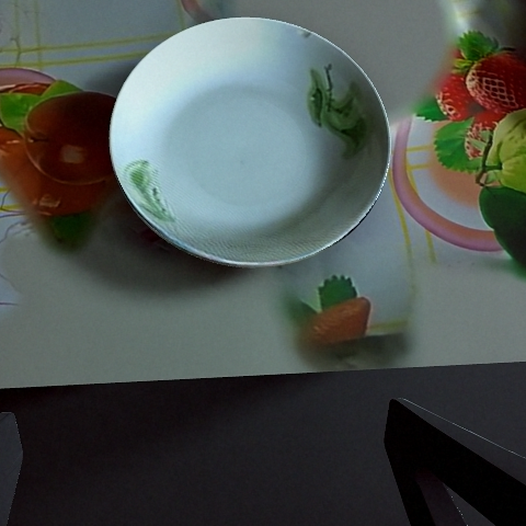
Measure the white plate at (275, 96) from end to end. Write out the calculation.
Actual span ≈ 16.4 cm
Opposite edges: (109, 143), (391, 143)
Span in the image = 391 - 109 = 282 px
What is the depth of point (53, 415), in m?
1.015
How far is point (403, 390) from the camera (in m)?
1.029
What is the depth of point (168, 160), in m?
0.285
